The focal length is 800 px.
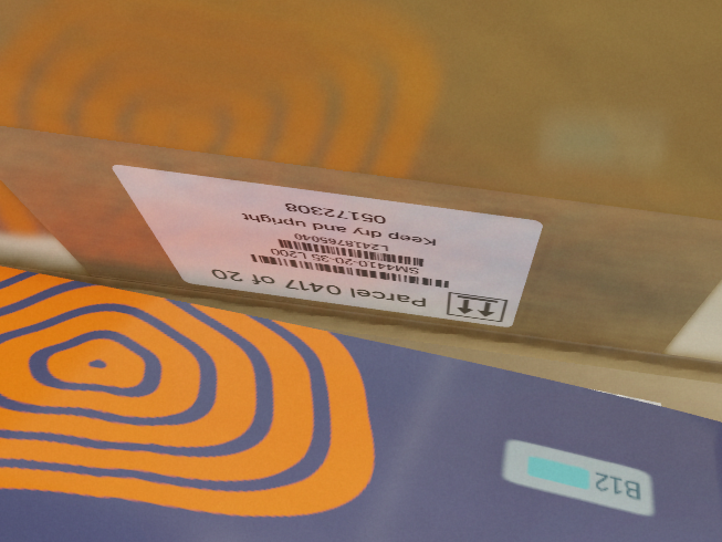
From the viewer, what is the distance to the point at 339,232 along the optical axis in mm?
151

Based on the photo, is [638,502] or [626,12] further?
[638,502]

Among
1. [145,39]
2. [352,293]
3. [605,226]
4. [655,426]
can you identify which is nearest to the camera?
[145,39]

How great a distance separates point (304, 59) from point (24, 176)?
7.3cm

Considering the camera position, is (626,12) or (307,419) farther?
(307,419)

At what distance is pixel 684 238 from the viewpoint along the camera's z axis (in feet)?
0.43

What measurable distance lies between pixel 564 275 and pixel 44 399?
3.92 inches

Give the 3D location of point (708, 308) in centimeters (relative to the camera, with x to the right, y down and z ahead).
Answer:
(6.8, 0.7, 15.2)

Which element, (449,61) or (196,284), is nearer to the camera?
(449,61)

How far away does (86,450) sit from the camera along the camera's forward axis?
141mm

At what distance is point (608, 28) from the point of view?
0.09 metres

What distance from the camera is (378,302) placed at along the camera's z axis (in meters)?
0.18

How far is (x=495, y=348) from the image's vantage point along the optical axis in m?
0.19

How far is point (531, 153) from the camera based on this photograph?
0.381 ft

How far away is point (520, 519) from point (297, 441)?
0.137 ft

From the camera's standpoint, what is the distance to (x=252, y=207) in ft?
0.49

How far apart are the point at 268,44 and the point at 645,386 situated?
0.435ft

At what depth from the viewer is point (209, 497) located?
133 mm

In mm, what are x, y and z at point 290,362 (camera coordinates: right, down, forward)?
(-14, 19, 163)

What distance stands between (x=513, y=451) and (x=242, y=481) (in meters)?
0.05

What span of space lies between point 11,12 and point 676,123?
8.9cm

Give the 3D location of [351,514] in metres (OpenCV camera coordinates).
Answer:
(-0.002, 0.040, 0.131)

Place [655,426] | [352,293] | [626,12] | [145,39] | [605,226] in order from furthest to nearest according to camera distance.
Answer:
1. [352,293]
2. [655,426]
3. [605,226]
4. [145,39]
5. [626,12]
